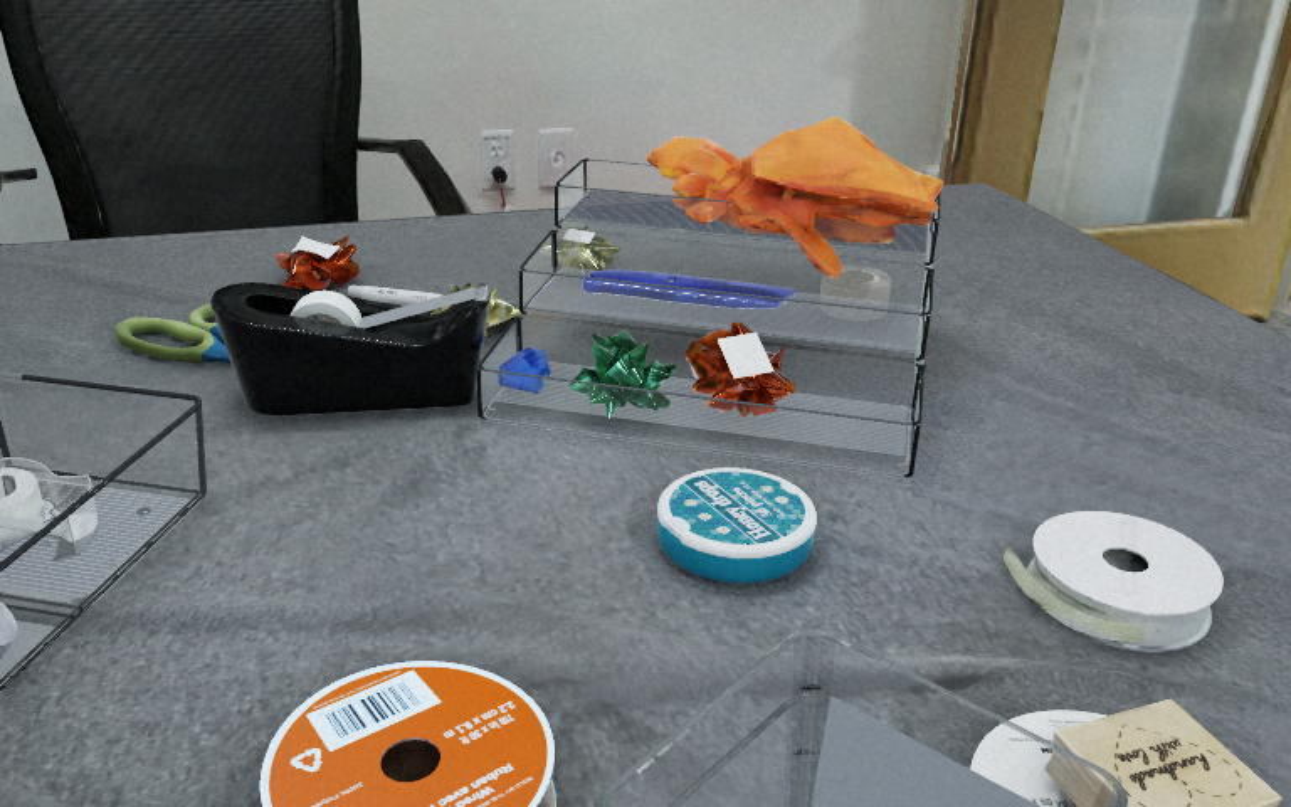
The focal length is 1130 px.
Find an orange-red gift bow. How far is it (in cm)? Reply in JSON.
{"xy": [733, 377], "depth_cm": 64.7}
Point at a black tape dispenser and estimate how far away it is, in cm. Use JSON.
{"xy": [390, 370], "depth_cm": 66.4}
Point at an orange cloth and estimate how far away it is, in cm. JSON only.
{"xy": [804, 157], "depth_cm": 74.0}
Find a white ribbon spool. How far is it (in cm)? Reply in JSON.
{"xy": [1164, 589], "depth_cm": 50.2}
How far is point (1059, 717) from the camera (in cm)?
42.7
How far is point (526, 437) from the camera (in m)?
0.654
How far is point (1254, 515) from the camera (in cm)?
59.9
